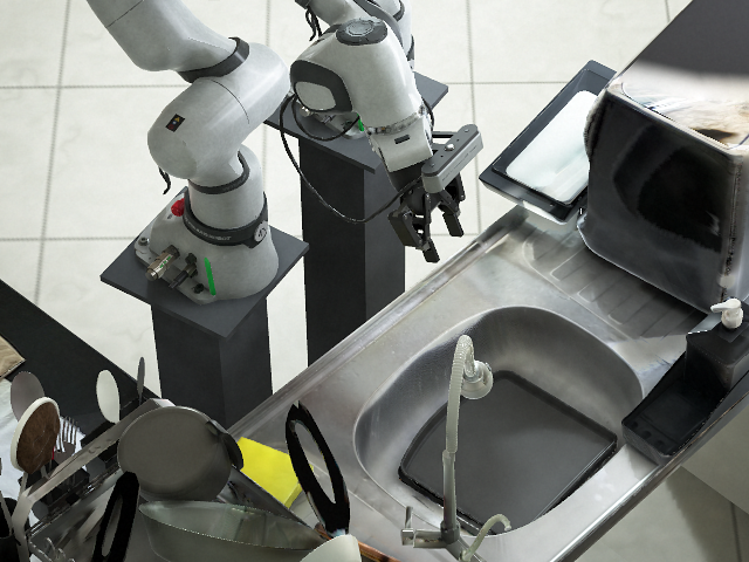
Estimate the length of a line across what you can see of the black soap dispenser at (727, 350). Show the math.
Real span ≈ 10.0 cm
Endpoints: (698, 323), (748, 369)
Apparent span = √((748 - 698)² + (369 - 323)²) = 68 px
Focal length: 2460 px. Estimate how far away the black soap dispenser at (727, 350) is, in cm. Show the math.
Depth = focal length × real span / apparent span = 2460 × 10.0 / 68 = 361.8 cm
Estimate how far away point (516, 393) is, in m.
3.79
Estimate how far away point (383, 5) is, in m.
3.78
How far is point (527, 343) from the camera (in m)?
3.81
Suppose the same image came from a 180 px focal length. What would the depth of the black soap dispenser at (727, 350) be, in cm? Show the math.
Depth = focal length × real span / apparent span = 180 × 10.0 / 68 = 26.5 cm
